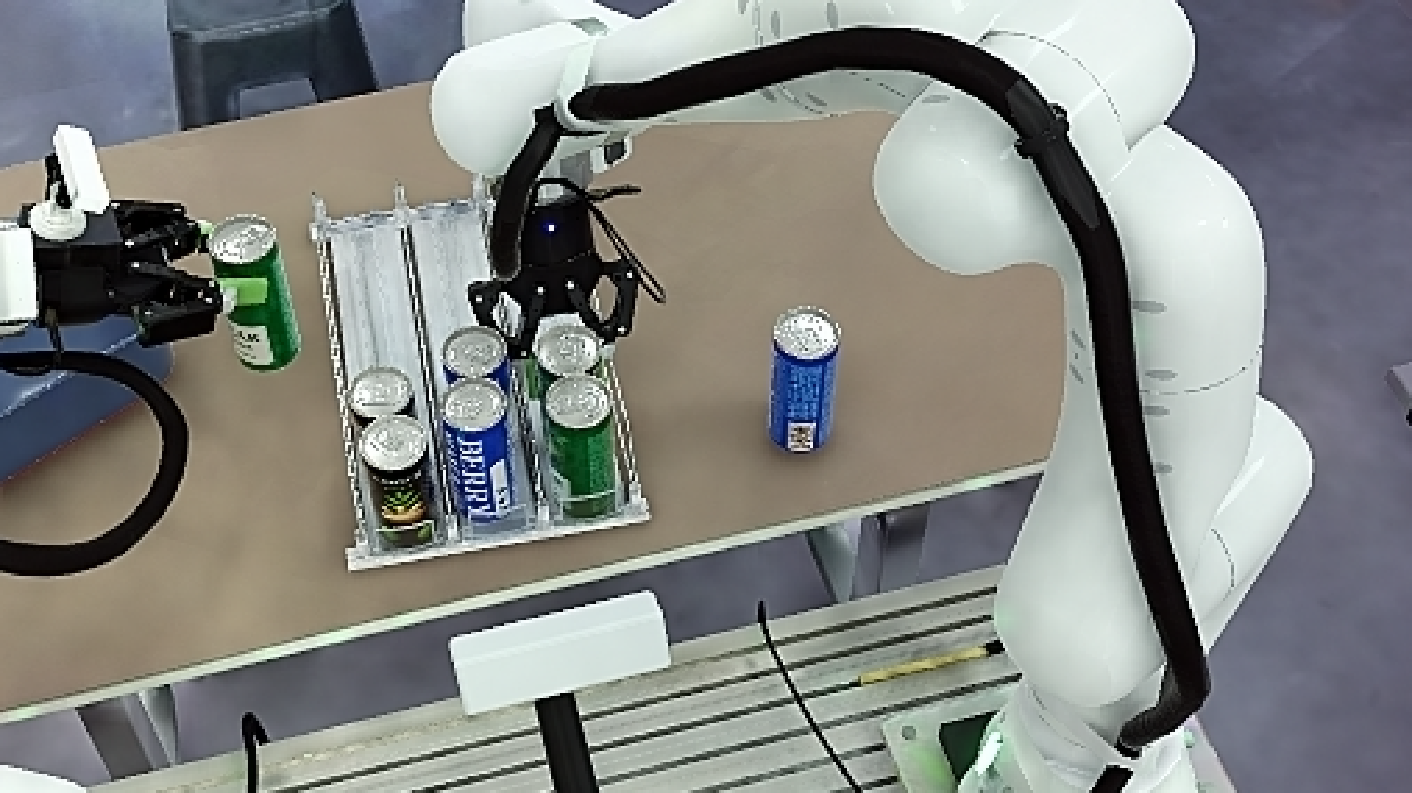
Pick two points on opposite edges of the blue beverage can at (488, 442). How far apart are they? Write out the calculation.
Actual span ≈ 5.2 cm
Endpoints: (446, 450), (512, 439)
Span in pixels = √((512 − 446)² + (450 − 439)²) = 67 px
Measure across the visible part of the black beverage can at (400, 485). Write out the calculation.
Actual span ≈ 9.1 cm
Endpoints: (388, 414), (408, 525)
Span in pixels = √((408 − 388)² + (525 − 414)²) = 113 px
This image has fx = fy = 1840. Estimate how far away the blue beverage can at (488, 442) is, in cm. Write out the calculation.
Distance = focal length × actual span ÷ span in pixels = 1840 × 5.2 ÷ 67 = 142.8 cm
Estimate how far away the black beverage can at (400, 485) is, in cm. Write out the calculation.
Distance = focal length × actual span ÷ span in pixels = 1840 × 9.1 ÷ 113 = 148.2 cm
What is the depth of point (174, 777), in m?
1.52
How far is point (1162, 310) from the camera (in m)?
1.00
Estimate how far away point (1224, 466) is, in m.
1.09
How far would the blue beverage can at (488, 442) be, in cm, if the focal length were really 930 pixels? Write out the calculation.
Distance = focal length × actual span ÷ span in pixels = 930 × 5.2 ÷ 67 = 72.2 cm
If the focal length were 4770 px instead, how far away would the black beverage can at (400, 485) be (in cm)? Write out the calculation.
Distance = focal length × actual span ÷ span in pixels = 4770 × 9.1 ÷ 113 = 384.1 cm
